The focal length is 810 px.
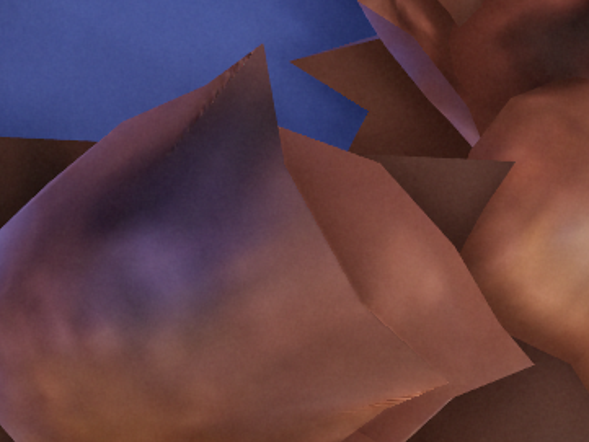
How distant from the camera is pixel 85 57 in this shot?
0.319 ft

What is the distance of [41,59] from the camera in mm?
96

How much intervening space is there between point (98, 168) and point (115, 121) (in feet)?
0.167

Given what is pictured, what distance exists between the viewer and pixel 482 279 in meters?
0.074

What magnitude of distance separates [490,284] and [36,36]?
0.191ft

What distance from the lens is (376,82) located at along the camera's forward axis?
0.098 metres

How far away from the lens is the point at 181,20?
0.099 meters

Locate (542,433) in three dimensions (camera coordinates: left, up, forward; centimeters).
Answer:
(-2.5, -2.1, 7.9)

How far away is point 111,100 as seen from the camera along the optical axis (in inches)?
3.89

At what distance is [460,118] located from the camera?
87 millimetres

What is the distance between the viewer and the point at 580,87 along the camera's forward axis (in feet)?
0.264

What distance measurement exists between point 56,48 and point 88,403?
0.195 ft

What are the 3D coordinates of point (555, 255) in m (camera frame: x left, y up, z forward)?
(-0.024, -0.003, 0.071)

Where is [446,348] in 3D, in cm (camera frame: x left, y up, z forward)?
(-1.2, -1.0, 6.0)

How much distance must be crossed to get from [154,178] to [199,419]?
0.55 inches

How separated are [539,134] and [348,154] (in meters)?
0.021

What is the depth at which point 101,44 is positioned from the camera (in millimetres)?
97
